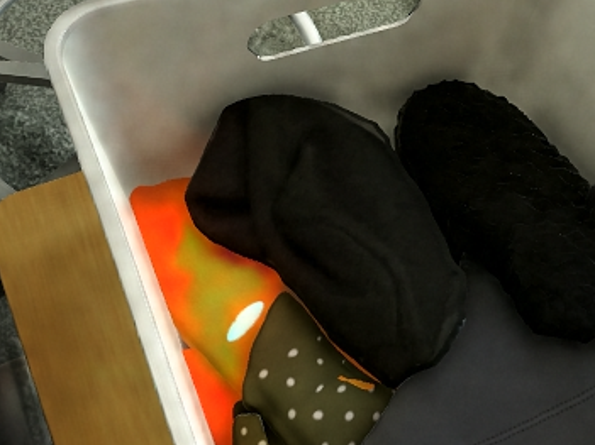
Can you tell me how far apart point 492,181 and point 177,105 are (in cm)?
18.3

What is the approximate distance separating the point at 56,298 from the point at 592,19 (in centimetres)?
34.7

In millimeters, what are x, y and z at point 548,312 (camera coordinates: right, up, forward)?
(127, -45, 383)

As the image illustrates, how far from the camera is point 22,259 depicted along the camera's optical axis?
480mm

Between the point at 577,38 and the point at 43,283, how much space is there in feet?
1.13

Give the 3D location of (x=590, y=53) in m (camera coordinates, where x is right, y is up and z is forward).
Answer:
(0.168, 0.097, 0.435)

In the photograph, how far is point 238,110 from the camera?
1.442ft

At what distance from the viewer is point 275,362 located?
0.38m

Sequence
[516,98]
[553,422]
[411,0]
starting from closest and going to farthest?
[553,422]
[516,98]
[411,0]

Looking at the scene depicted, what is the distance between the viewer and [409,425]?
36.2 cm

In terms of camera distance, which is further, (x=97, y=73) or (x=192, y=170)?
(x=192, y=170)

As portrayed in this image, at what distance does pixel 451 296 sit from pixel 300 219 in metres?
0.09

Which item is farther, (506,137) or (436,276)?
(506,137)

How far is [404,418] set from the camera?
36.5cm

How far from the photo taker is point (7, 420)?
1087 millimetres

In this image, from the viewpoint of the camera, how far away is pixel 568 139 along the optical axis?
0.48 m

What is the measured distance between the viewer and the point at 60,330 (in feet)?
1.51
